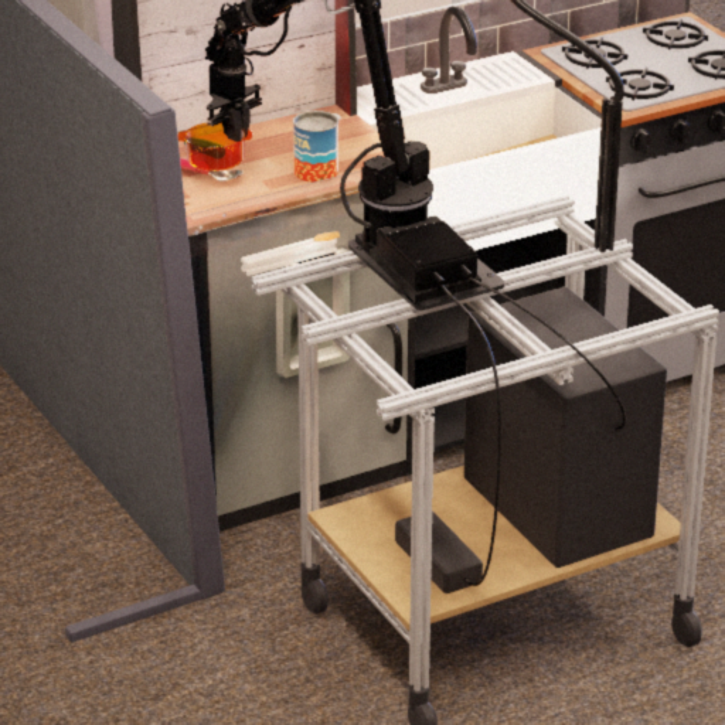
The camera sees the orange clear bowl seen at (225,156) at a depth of 3.48 m.
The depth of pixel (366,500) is 3.51 m.
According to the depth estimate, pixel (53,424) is 3.98 m from the camera.
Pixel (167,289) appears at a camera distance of 3.31 m.
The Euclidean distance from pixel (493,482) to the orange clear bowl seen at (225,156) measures 0.58 m.
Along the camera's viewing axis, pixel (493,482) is 3.47 m out.
